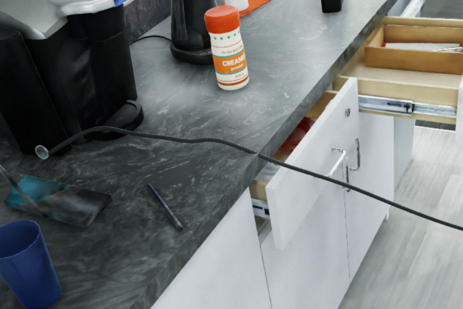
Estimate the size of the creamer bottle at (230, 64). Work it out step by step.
Physical size ≈ 13.0 cm
Opposite edges: (224, 33), (235, 89)
Apparent size = sqrt((235 - 224)^2 + (89 - 33)^2) = 57 px
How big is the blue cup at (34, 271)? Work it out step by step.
Physical size ≈ 13.5 cm
Opposite edges: (1, 226), (56, 301)
Apparent size = sqrt((56 - 1)^2 + (301 - 226)^2) = 93 px
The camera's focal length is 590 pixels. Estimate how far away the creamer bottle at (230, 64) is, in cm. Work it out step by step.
Distance = focal length * physical size / apparent size = 590 * 13.0 / 57 = 134.6 cm
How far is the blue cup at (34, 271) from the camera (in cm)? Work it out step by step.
Distance = focal length * physical size / apparent size = 590 * 13.5 / 93 = 85.6 cm
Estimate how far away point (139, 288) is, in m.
0.860
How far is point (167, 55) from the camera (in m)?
1.521
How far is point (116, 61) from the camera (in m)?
1.229
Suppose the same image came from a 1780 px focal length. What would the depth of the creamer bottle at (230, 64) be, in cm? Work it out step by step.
Distance = focal length * physical size / apparent size = 1780 * 13.0 / 57 = 406.0 cm
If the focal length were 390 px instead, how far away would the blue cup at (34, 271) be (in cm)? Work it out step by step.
Distance = focal length * physical size / apparent size = 390 * 13.5 / 93 = 56.6 cm
